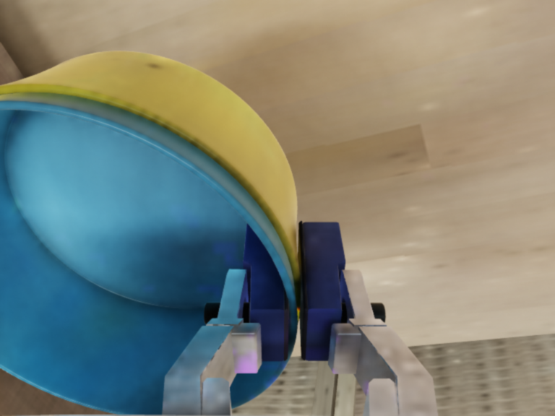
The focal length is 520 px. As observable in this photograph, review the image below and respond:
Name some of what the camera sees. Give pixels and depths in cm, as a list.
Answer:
- yellow bowl (211, 125): 13.0 cm

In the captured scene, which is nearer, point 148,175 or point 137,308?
point 148,175

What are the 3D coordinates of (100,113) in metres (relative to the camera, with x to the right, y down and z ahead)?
(-0.037, -0.020, 0.111)

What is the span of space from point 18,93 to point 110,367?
4.27 inches

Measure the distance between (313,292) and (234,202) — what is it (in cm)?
3.3

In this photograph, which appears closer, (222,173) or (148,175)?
(222,173)

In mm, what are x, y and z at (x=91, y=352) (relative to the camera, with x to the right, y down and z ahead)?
(-68, 53, 190)

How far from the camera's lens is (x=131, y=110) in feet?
0.380

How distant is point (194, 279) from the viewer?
0.195 metres

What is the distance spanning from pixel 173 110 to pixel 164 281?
9.2 cm

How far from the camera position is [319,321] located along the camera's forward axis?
0.130 m

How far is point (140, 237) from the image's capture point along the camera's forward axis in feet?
0.613

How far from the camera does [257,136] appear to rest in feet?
0.489

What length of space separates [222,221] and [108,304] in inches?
2.52

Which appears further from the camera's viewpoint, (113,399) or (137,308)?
(137,308)

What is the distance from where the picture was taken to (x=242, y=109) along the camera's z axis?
152 mm

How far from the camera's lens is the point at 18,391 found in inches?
9.62

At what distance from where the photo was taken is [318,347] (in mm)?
136
